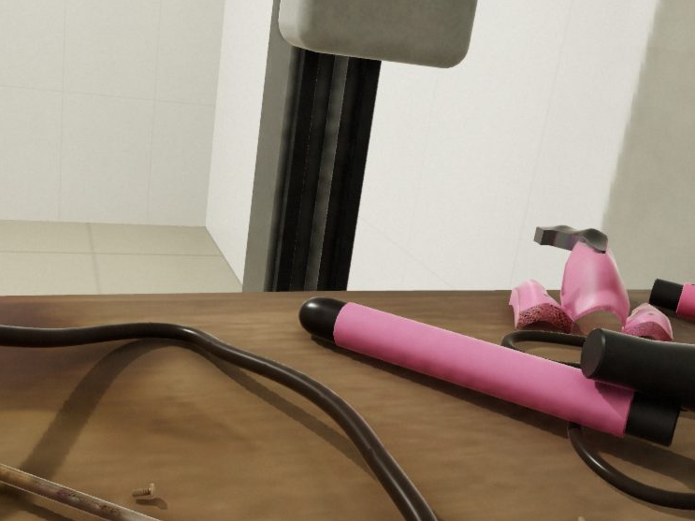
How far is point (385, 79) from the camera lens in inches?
57.76

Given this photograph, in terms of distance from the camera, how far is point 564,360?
0.336m

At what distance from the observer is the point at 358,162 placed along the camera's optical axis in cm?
81.1

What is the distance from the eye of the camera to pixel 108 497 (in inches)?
7.96

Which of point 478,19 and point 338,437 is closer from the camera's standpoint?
point 338,437

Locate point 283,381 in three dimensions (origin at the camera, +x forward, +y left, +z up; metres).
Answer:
(0.245, 0.021, -0.039)

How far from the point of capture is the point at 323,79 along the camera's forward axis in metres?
0.781

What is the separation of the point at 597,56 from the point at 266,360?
78.1 centimetres

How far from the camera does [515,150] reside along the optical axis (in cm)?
105.9

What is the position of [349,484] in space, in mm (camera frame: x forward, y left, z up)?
(224, -1, -67)

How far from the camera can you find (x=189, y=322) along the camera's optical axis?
31.8 cm

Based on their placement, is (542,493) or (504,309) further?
(504,309)

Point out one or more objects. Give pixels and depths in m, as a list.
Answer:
- black power cord (350, 418): 0.212 m

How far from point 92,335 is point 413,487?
0.470ft

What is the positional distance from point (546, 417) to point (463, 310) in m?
0.105

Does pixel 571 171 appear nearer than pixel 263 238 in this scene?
No

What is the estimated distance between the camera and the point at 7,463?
0.688ft

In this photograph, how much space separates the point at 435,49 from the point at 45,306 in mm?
467
